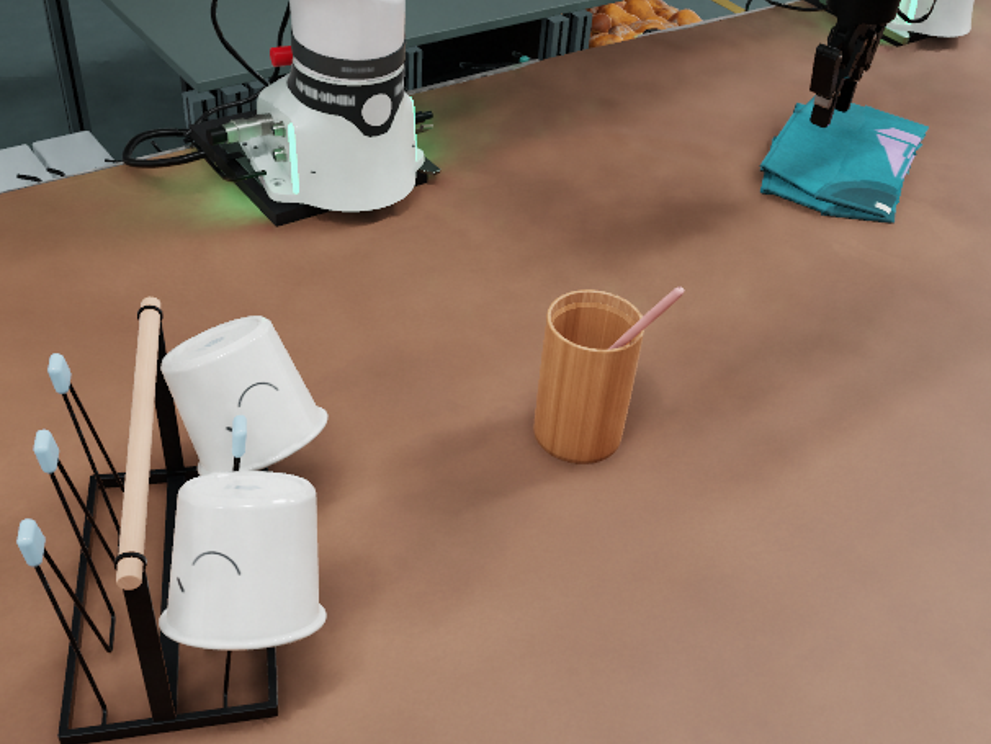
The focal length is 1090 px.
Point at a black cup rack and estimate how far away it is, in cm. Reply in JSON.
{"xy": [161, 672], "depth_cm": 66.7}
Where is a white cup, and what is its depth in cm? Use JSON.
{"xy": [224, 569], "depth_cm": 63.6}
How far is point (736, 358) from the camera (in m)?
1.070
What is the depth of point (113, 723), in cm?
69.3
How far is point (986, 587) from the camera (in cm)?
88.0
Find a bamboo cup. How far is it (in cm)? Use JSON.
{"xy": [584, 398], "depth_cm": 88.3}
